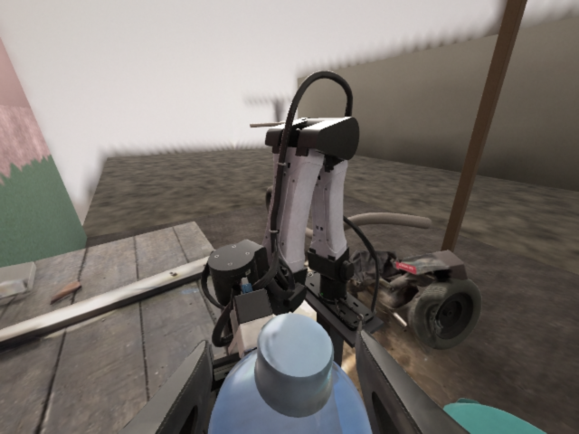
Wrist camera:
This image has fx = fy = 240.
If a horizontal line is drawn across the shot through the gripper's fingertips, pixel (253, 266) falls above it.
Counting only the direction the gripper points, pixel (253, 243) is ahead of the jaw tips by 0.209m.
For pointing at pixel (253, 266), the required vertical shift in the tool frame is down.
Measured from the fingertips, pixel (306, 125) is 0.350m away.
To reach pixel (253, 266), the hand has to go left.
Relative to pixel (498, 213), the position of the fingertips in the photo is lower.
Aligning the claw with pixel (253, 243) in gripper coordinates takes 0.040m left and 0.078m down.
